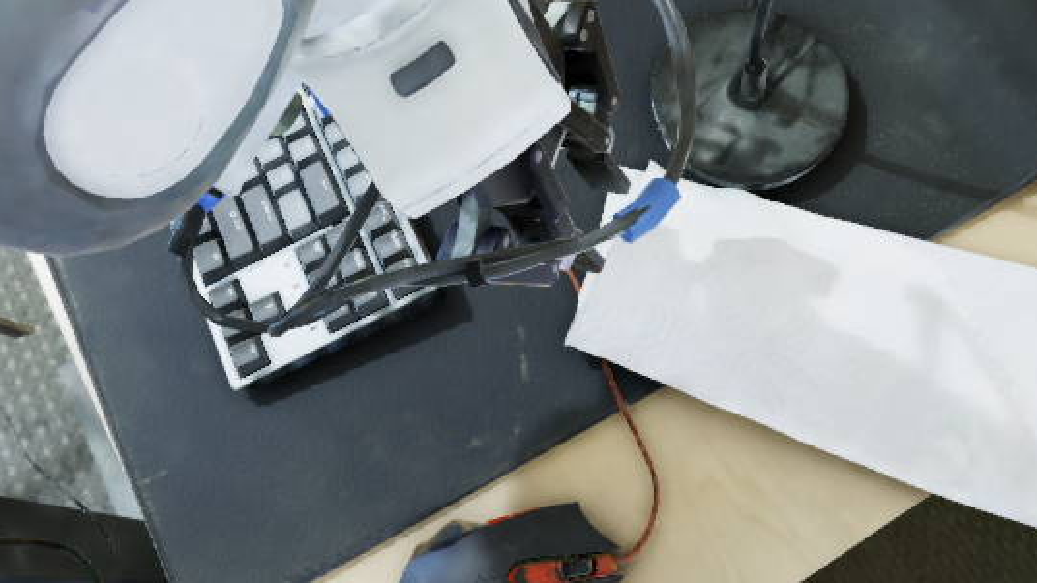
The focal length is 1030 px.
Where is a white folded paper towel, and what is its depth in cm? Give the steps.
Location: (945, 345)
Edge pixels: (809, 445), (878, 230)
Apparent span = sqrt((878 - 809)**2 + (445 - 230)**2) = 226 px
Actual span ~ 13.7 cm
Distance = focal length * actual span / apparent span = 1030 * 13.7 / 226 = 62.4 cm
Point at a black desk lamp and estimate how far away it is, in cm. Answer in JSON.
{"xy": [757, 126], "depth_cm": 62.9}
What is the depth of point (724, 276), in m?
0.58
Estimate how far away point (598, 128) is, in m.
0.48
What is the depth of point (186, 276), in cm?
38.8
